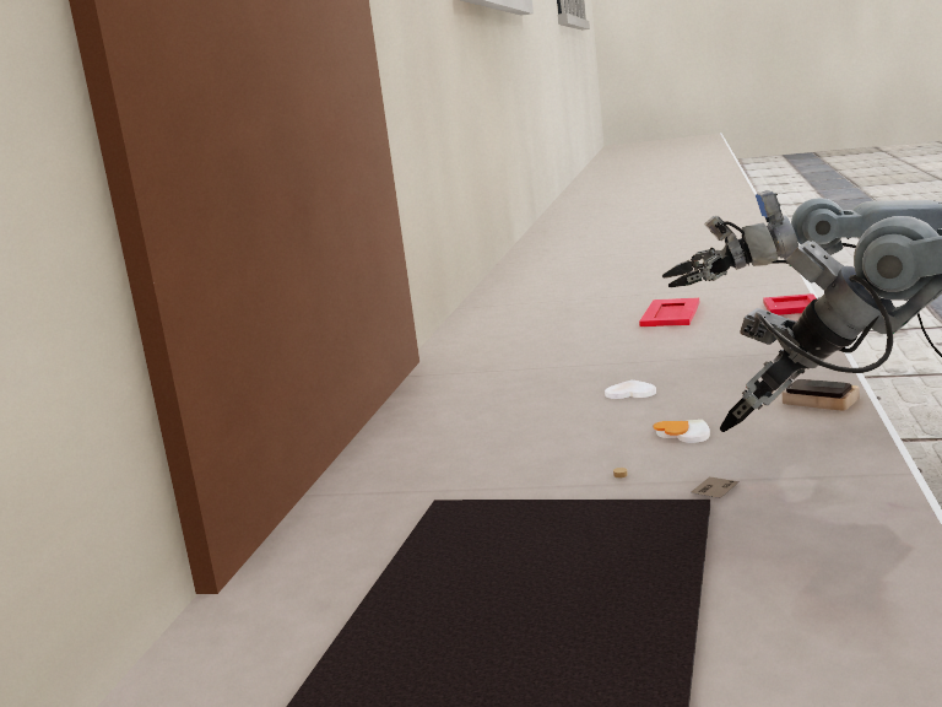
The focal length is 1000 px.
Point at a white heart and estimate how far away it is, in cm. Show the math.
Position in the image: (644, 388)
Edges: (604, 390), (655, 388)
Size in pixels = √((655 - 604)² + (390 - 388)²) = 51 px
Real size ≈ 9.0 cm
Depth = focal length · real size / size in pixels = 1000 · 9.0 / 51 = 176.5 cm
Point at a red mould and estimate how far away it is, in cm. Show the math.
Position in the image: (661, 308)
Edges: (643, 313), (696, 311)
Size in pixels = √((696 - 643)² + (313 - 311)²) = 53 px
Real size ≈ 11.7 cm
Depth = focal length · real size / size in pixels = 1000 · 11.7 / 53 = 220.8 cm
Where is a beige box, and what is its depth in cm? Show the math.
Position in the image: (804, 401)
Edges: (782, 401), (859, 397)
Size in pixels = √((859 - 782)² + (401 - 397)²) = 77 px
Real size ≈ 11.9 cm
Depth = focal length · real size / size in pixels = 1000 · 11.9 / 77 = 154.5 cm
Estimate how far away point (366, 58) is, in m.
1.94
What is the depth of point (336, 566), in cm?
127.2
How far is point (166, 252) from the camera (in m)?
1.17
